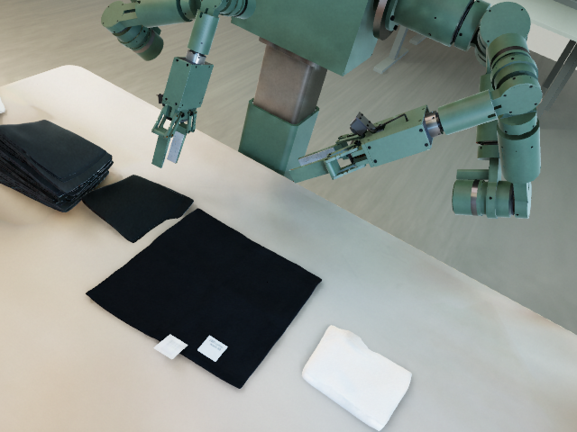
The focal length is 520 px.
(1) Which has the lower depth value, the folded white towel at (x=376, y=400) or the folded black towel at (x=139, y=202)?
A: the folded white towel
B: the folded black towel
Solution: A
(2) Estimate depth: point (x=238, y=111).
A: 166 inches
B: 80 inches
C: 238 inches
D: 116 inches
Solution: D
(3) Estimate the camera's range to point (x=473, y=304).
A: 44 inches
B: 128 inches
C: 75 inches
Solution: A
(4) I'm trying to figure out if point (x=266, y=163) or point (x=166, y=334) is closer to the camera. Which?
A: point (x=266, y=163)
B: point (x=166, y=334)
Solution: B
(5) Which has the larger distance to the camera, point (x=331, y=367) or point (x=381, y=155)?
A: point (x=331, y=367)
B: point (x=381, y=155)
Solution: A
(6) How far away does point (x=521, y=373) sit from the point where this was shot?
A: 14 inches
B: 23 inches
C: 40 inches
Solution: C
(7) If you stretched a string from the folded black towel at (x=139, y=202) straight to point (x=266, y=163), how long would it be?
A: 15 inches
B: 39 inches
C: 25 inches
D: 63 inches
Solution: A
